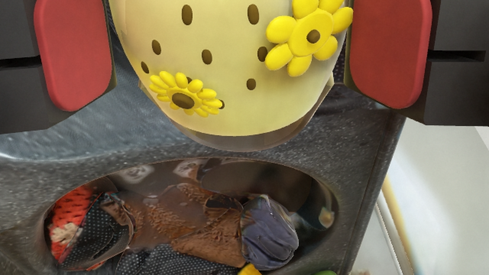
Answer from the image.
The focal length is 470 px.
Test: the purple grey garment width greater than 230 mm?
no

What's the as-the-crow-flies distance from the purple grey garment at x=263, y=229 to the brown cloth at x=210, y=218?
94 mm

